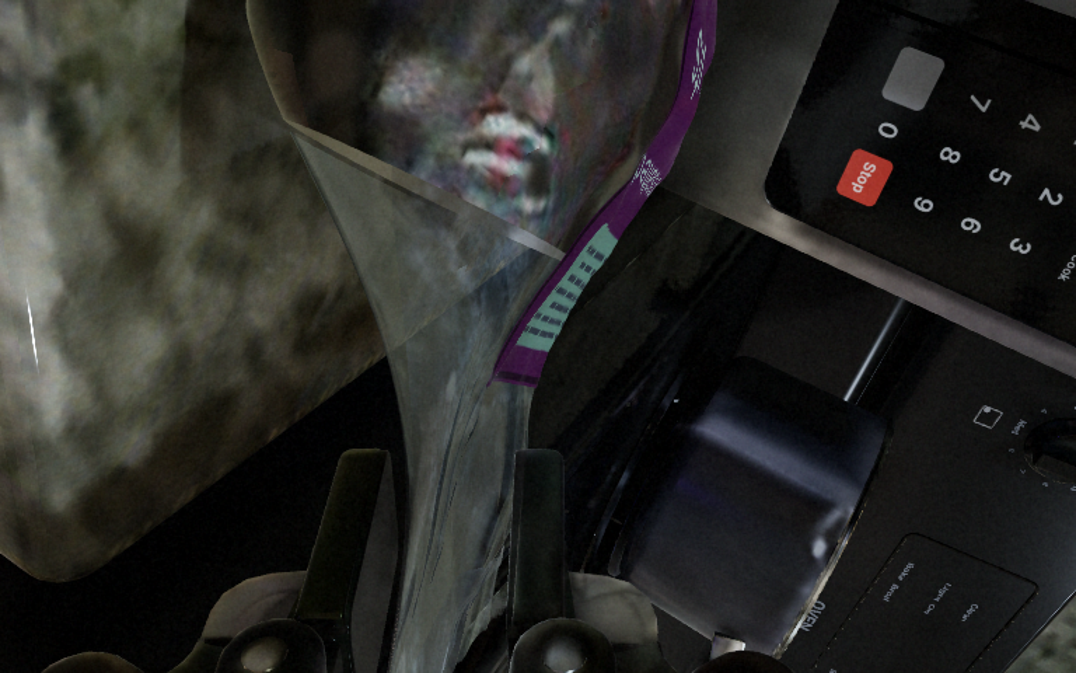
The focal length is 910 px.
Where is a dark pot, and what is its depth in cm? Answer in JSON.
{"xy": [762, 433], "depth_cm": 44.0}
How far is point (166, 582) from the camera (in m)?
0.231
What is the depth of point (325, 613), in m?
0.111
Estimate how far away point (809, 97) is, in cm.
26.1
